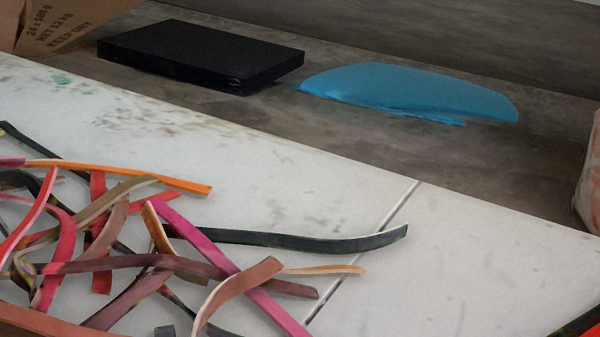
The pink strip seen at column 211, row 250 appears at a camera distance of 38 cm.
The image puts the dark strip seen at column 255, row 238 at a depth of 41 cm.
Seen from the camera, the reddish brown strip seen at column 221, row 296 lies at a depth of 34 cm.
